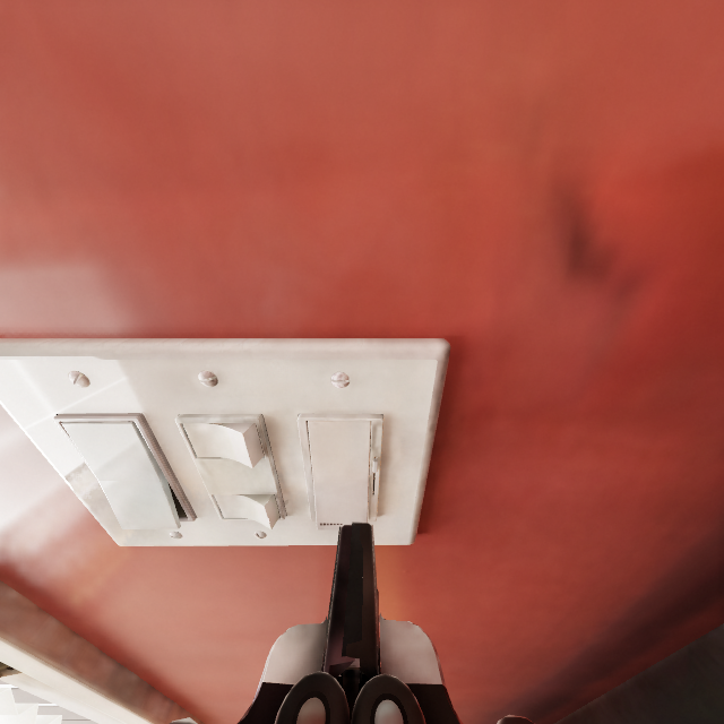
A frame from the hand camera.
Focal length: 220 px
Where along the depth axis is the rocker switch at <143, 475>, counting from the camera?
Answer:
94 millimetres
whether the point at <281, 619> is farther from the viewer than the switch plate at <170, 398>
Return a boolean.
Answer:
true
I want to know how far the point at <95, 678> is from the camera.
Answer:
209 millimetres
